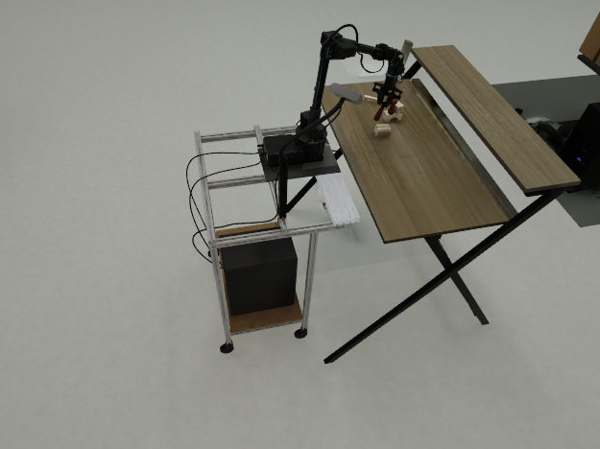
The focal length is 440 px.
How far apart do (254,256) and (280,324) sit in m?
0.349

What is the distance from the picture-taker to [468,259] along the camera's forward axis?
1383mm

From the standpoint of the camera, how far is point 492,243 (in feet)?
4.400

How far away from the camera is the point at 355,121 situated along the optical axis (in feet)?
5.258

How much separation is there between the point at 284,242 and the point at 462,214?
23.18 inches

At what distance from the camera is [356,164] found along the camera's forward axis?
56.90 inches

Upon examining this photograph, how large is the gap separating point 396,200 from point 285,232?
35.6 cm

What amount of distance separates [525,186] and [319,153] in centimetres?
61.5

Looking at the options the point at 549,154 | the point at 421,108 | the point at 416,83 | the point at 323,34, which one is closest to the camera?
the point at 323,34

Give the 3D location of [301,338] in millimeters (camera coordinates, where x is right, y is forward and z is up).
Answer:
(8, 1804, -466)

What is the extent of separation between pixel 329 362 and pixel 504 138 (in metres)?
1.031

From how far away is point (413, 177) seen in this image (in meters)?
1.414

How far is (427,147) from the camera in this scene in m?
1.522

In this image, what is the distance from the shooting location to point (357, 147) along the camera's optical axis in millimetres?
1505

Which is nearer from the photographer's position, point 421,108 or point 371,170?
point 371,170

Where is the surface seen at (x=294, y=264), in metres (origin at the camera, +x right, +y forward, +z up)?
(-0.020, 1.505, -0.136)

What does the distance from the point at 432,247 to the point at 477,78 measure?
697 mm

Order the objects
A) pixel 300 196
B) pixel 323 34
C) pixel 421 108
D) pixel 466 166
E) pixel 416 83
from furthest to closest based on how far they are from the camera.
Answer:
pixel 300 196 > pixel 416 83 > pixel 421 108 > pixel 466 166 > pixel 323 34

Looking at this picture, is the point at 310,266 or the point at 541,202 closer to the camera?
the point at 541,202

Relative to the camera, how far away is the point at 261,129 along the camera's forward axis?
5.211 feet

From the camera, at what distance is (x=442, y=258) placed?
1.382 metres

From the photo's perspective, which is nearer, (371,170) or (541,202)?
(541,202)

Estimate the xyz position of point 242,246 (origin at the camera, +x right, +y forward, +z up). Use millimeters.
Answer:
(-198, 1514, -74)
